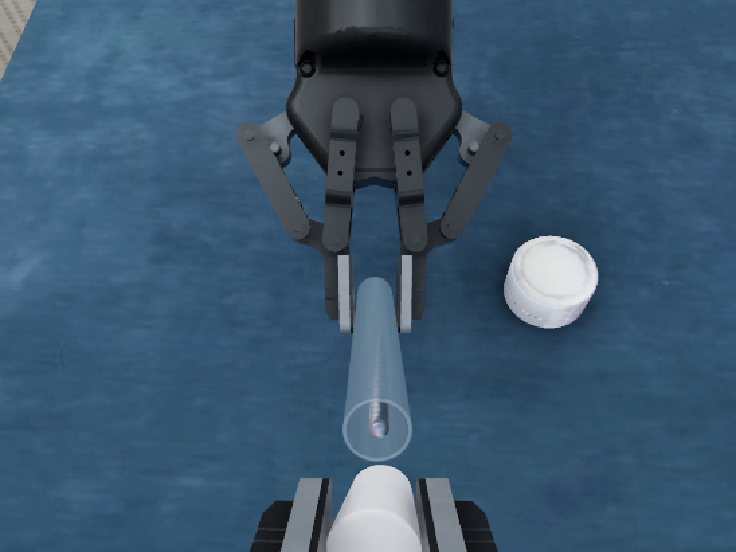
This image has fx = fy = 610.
Which one is less far from the gripper tips: the clear tube @ [378, 384] or the white round lid @ [535, 290]?
clear tube
